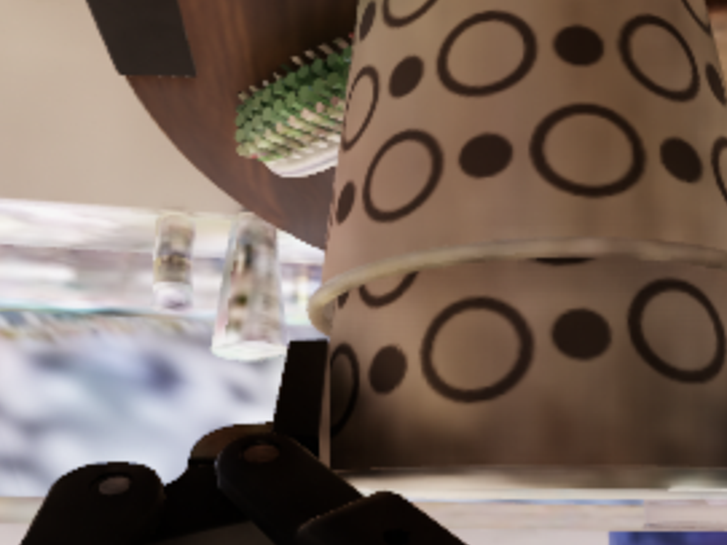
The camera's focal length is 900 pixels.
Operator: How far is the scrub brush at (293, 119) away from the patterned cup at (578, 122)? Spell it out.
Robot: one hundred sixty-three millimetres
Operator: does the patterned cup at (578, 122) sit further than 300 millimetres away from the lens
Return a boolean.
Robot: false
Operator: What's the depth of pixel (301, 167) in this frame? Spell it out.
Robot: three hundred twenty-nine millimetres
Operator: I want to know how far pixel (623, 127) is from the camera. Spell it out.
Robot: one hundred forty millimetres
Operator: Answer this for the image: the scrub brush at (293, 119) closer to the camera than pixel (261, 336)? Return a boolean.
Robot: true
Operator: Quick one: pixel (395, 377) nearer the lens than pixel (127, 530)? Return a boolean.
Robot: false
